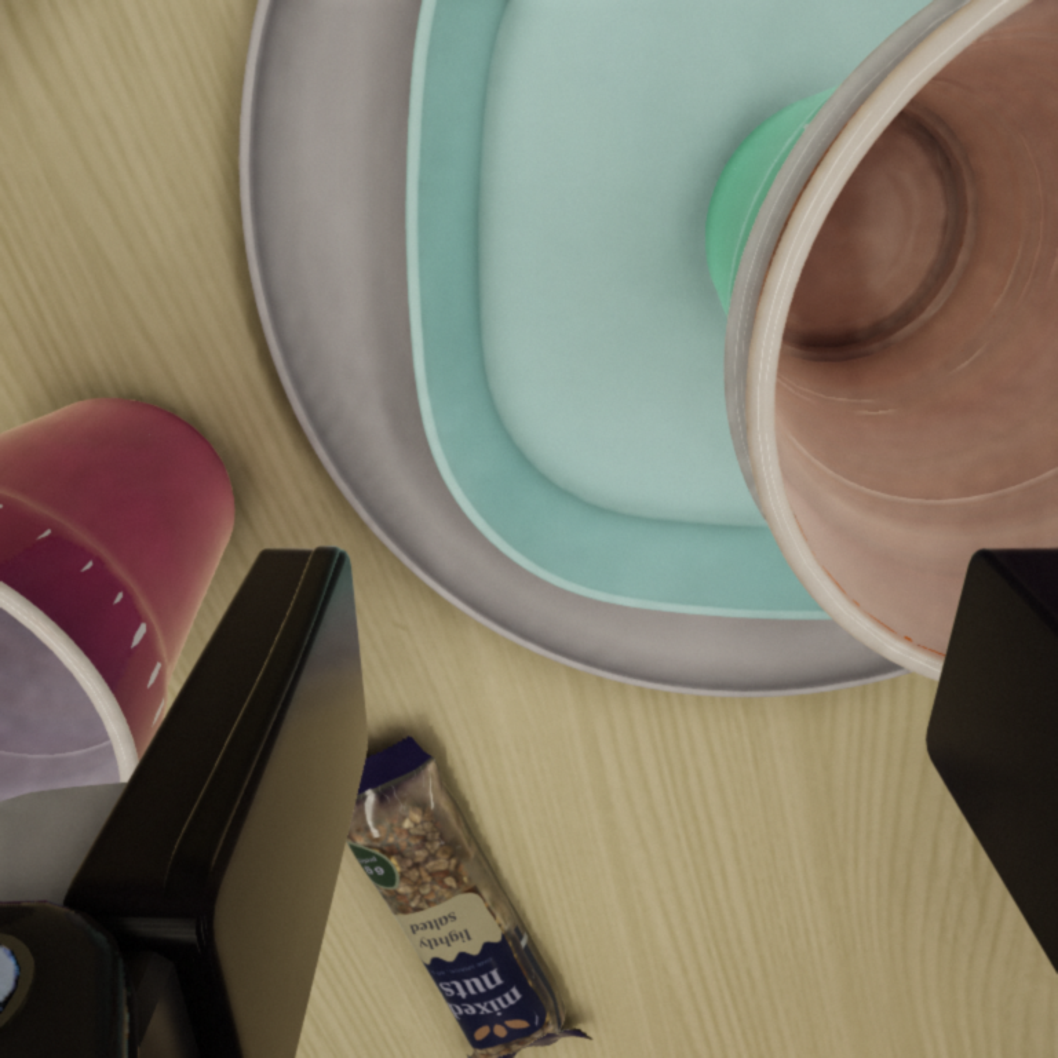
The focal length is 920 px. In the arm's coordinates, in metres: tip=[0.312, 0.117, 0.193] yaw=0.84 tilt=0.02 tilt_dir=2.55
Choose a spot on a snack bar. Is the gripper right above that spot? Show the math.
Snack bar: pixel (453, 882)
Going straight down, the gripper lands at: (573, 280)
Gap right in the image ≈ -0.037 m
Gap up in the image ≈ -0.200 m
Image right, in the arm's axes = (cos(yaw), sin(yaw)) = (cos(0.84), sin(0.84)) = (0.667, 0.745)
Image up, in the arm's axes = (-sin(yaw), cos(yaw)) = (-0.745, 0.667)
Move = gap right × image right + gap up × image up = -0.037 × (0.667, 0.745) + (-0.200) × (-0.745, 0.667) = (0.124, -0.161) m
Goal = tip + move = (0.312, 0.117) + (0.124, -0.161) = (0.436, -0.044) m
Length of the move = √(0.124² + (-0.161)²) = 0.203 m
Lined up (within 0.02 m)? 0.203 ≥ 0.02, so no
